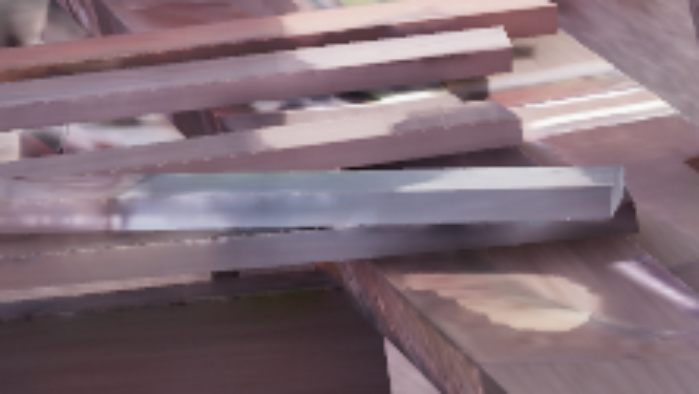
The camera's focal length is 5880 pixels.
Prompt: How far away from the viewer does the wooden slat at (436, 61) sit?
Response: 2.52 m from the camera.

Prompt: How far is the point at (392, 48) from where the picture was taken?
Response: It's roughly 2.53 m from the lens.

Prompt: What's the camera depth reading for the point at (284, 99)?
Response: Its depth is about 2.51 m.

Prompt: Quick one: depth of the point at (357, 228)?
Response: Maybe 2.27 m.

